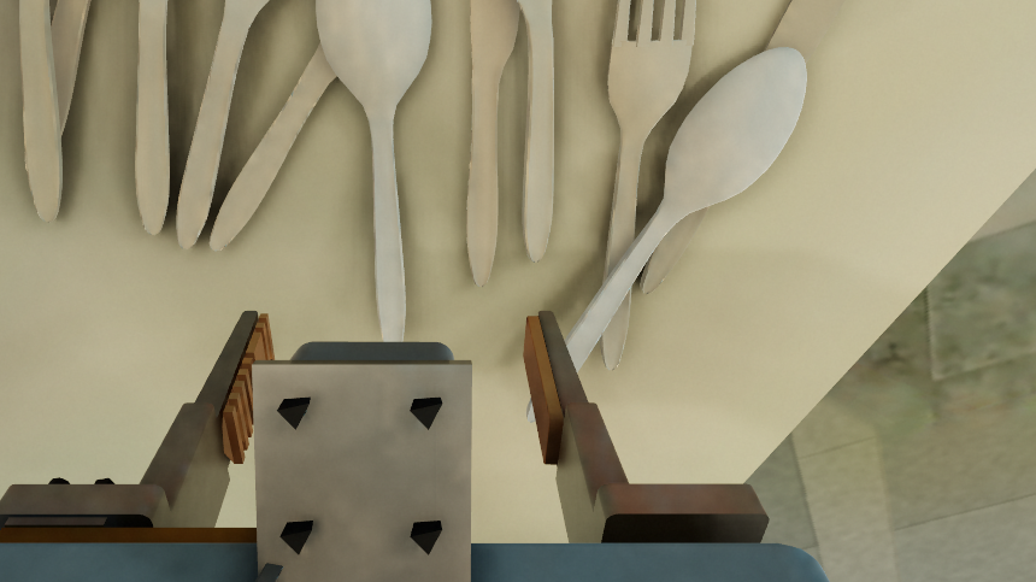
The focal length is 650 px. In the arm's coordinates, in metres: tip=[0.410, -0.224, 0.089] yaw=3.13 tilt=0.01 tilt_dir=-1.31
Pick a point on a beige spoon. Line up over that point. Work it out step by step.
Beige spoon: pixel (361, 13)
Spot straight below the gripper: (406, 222)
Offset right in the image: about -0.012 m
Offset up in the image: about 0.074 m
Image right, in the arm's axes = (cos(yaw), sin(yaw)) = (cos(3.13), sin(3.13)) = (-1.000, 0.012)
Image up, in the arm's axes = (-sin(yaw), cos(yaw)) = (-0.012, -1.000)
Move = offset right * image right + offset up * image up = -0.012 * (-1.000, 0.012) + 0.074 * (-0.012, -1.000) = (0.011, -0.074) m
Goal = tip + move = (0.410, -0.224) + (0.011, -0.074) = (0.421, -0.298) m
Distance to move = sqrt(0.011^2 + (-0.074)^2) = 0.075 m
Lined up already (within 0.02 m)? 0.075 >= 0.02, so no
